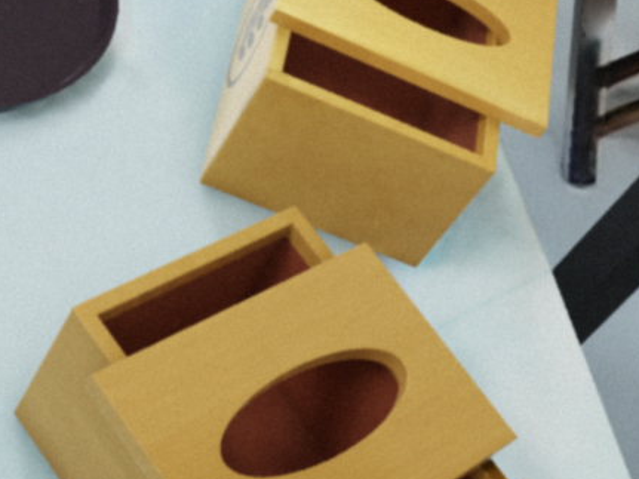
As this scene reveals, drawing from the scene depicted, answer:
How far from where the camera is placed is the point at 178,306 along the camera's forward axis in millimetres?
667

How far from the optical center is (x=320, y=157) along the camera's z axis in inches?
29.67

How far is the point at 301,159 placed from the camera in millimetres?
756

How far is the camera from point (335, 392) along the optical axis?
69.4 cm

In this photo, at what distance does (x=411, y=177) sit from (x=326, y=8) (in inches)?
3.52

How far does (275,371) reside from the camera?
2.026ft

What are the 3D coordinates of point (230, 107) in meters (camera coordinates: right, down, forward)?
(-0.043, -0.064, 0.775)

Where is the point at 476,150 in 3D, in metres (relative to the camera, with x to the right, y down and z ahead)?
(0.075, -0.043, 0.760)

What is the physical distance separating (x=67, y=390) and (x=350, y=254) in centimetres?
12.8

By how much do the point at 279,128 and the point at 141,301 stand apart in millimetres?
144

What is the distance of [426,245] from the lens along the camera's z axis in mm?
791

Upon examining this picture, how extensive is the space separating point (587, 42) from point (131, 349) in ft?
4.168

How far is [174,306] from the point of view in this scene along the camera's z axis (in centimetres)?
66.3

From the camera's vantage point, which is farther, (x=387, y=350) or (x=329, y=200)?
(x=329, y=200)

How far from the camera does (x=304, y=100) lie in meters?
0.726

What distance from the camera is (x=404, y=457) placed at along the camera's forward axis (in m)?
0.619

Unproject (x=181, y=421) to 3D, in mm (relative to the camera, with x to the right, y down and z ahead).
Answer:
(-50, 66, 588)

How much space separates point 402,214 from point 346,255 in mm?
116
